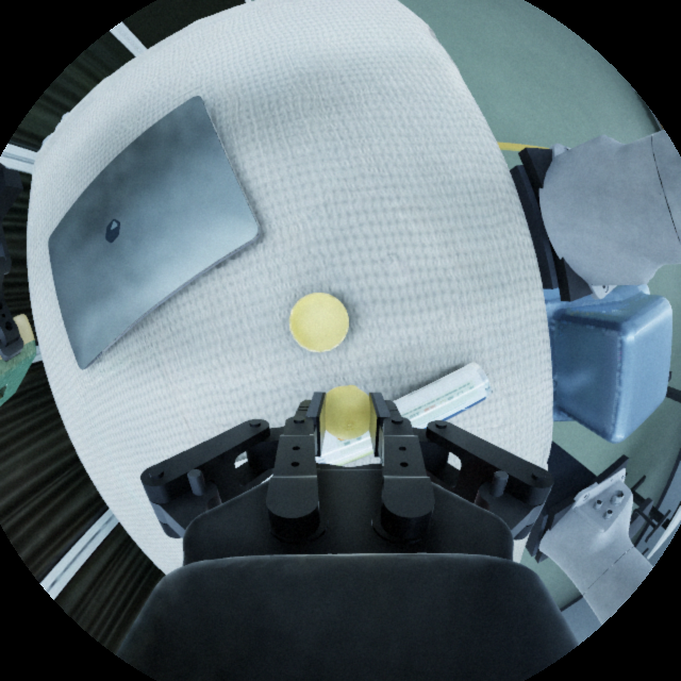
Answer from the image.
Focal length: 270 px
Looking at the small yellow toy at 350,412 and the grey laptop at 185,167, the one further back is the grey laptop.
